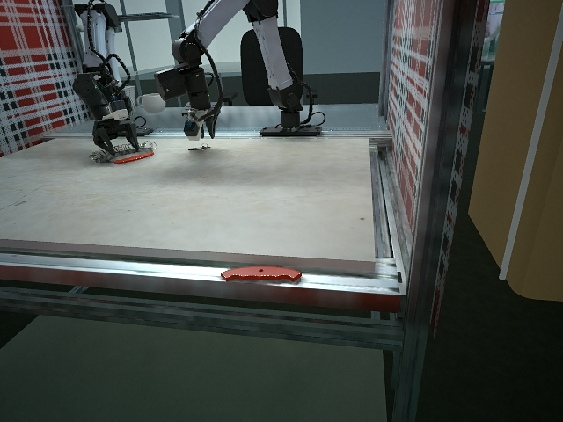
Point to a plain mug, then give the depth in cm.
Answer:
(157,105), 166.9 cm

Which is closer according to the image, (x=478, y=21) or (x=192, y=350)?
(x=478, y=21)

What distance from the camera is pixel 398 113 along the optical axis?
98.5cm

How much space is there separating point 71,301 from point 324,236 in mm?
428

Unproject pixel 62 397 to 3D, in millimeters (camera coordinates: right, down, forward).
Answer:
(-614, 523, 1056)

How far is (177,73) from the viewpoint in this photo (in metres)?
0.97

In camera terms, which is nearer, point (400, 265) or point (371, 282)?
point (371, 282)

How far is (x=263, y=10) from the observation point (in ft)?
3.30

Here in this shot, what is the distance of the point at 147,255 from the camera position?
0.60 meters

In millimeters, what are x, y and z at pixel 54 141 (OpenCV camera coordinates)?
(-793, -245, 1321)

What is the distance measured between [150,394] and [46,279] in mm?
605

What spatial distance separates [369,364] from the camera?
3.637 feet

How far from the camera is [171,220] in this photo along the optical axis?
687mm

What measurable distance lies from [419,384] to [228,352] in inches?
29.50

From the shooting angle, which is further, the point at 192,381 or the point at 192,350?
the point at 192,350

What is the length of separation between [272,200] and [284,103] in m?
0.51

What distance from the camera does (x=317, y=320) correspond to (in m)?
0.56

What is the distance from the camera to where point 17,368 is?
1.16 metres
